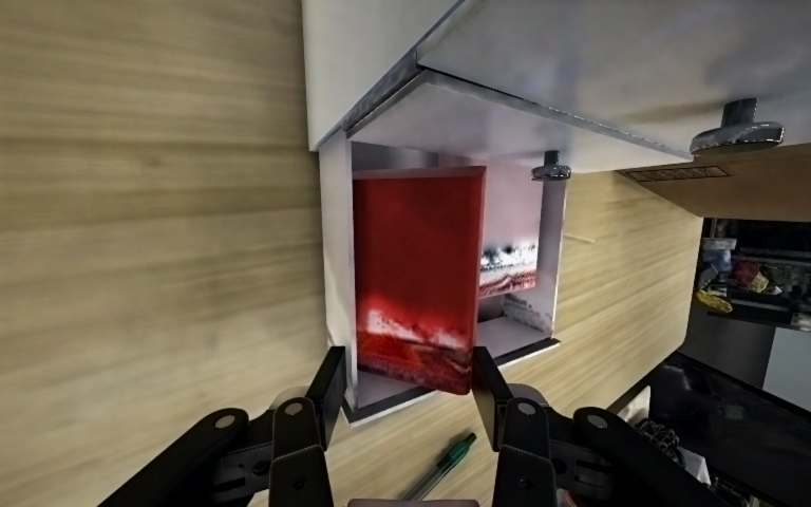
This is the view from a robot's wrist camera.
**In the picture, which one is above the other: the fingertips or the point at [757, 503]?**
The fingertips

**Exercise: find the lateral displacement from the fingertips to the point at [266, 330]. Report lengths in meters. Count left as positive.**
+0.078

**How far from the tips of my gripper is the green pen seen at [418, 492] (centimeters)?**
15.6

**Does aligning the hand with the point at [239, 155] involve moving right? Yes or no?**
No

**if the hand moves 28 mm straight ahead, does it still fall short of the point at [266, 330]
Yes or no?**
No

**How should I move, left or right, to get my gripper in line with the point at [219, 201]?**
left

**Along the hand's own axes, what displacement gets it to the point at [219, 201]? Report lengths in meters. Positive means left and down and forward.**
(+0.091, -0.080, +0.006)

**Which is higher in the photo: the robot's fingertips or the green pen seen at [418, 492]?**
The robot's fingertips

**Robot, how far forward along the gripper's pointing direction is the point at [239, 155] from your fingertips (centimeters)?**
1.1

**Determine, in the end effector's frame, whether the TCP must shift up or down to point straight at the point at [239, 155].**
up

